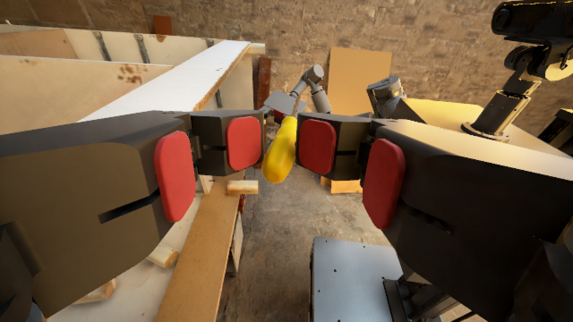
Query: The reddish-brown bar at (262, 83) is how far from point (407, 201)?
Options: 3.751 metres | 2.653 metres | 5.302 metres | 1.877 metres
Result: 1.877 metres
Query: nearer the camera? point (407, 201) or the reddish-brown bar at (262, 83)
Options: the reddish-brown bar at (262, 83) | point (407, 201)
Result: point (407, 201)
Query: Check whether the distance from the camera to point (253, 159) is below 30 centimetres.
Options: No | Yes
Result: Yes
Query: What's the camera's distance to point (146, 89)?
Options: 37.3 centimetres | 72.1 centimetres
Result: 37.3 centimetres
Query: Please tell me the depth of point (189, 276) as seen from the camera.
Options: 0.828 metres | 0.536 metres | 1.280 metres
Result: 0.536 metres
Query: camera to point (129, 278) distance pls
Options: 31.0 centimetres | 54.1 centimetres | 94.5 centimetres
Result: 54.1 centimetres
